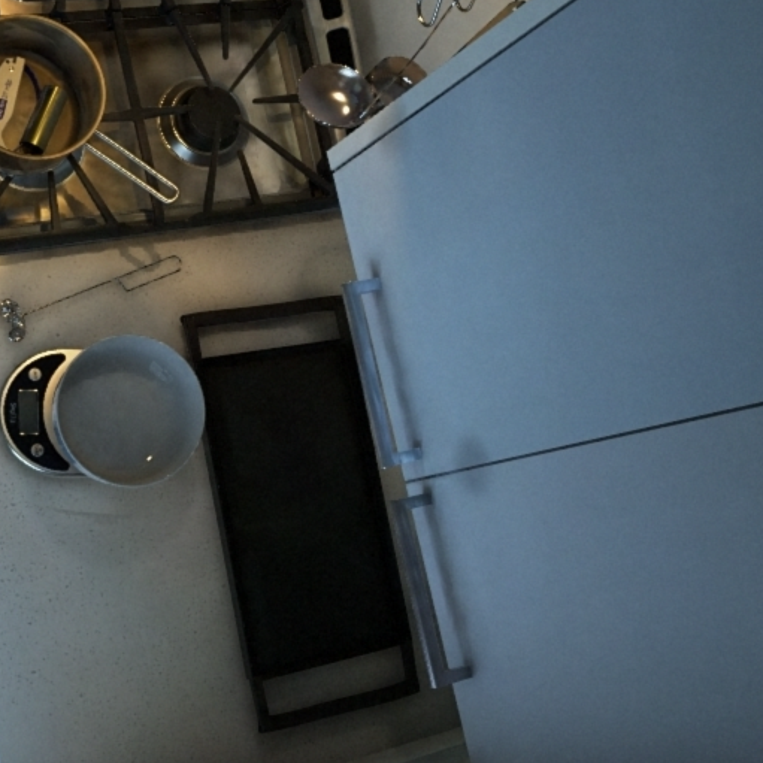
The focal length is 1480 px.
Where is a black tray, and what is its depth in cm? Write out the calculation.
Position in the image: (288, 441)
Edge pixels: (262, 304), (339, 715)
Apparent size = √((339 − 262)² + (715 − 304)²) = 418 px
Physical size ≈ 52.2 cm
Depth = focal length × physical size ÷ apparent size = 1480 × 52.2 ÷ 418 = 184.8 cm
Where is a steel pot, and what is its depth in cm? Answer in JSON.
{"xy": [6, 38], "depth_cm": 173.7}
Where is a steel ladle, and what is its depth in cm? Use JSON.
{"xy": [333, 102], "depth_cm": 156.8}
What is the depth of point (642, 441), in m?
1.048
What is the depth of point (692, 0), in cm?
92.8
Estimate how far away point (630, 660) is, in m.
1.105
